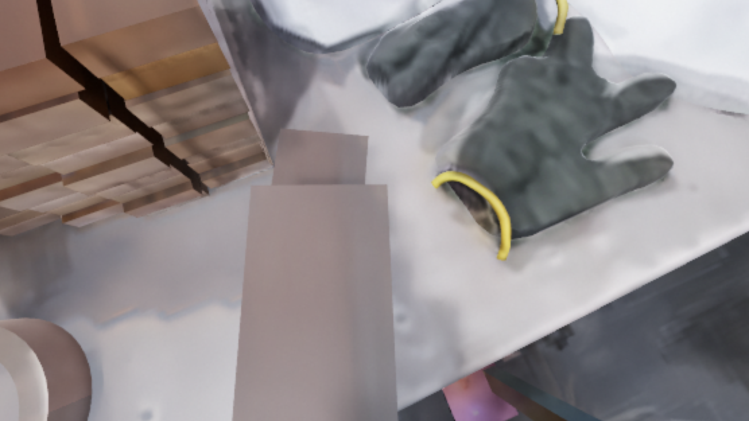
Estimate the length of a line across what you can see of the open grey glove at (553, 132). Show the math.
Real size ≈ 12.6 cm
Edges: (500, 71), (611, 199)
Size in the image = √((611 - 500)² + (199 - 71)²) = 169 px
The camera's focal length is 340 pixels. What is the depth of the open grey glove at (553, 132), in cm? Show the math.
Distance from the camera = focal length · real size / size in the image = 340 · 12.6 / 169 = 25.3 cm
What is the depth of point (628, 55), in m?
0.28
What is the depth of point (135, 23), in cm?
11.0
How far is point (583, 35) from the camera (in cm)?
28.2
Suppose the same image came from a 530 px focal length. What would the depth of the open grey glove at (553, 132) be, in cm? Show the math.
Distance from the camera = focal length · real size / size in the image = 530 · 12.6 / 169 = 39.5 cm
